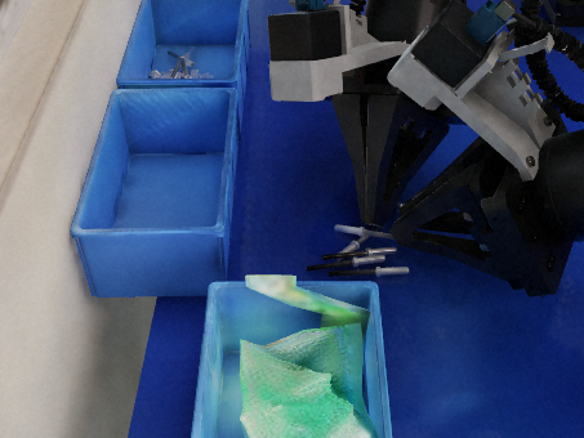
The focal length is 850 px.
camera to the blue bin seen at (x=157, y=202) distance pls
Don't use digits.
Fifty-six centimetres.
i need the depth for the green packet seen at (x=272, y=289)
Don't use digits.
Forty-one centimetres.
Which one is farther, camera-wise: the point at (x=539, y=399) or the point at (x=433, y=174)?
The point at (x=433, y=174).
